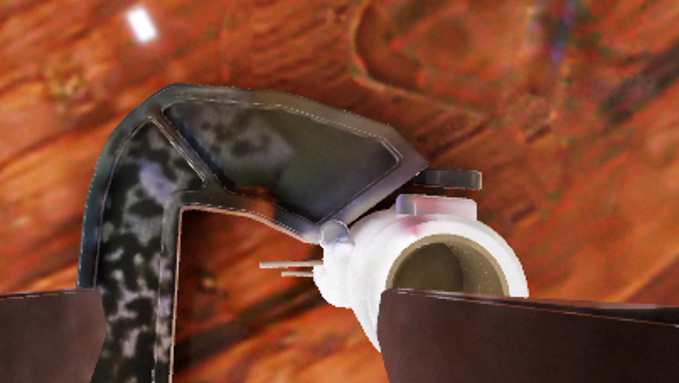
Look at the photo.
What's the depth of point (x=528, y=339) in this frame, in millimetres?
52 mm
What's the depth of point (x=152, y=292) in this frame, in millimetres?
161 mm
What's the depth of point (x=558, y=56) in this frame, in millimetres?
205 mm
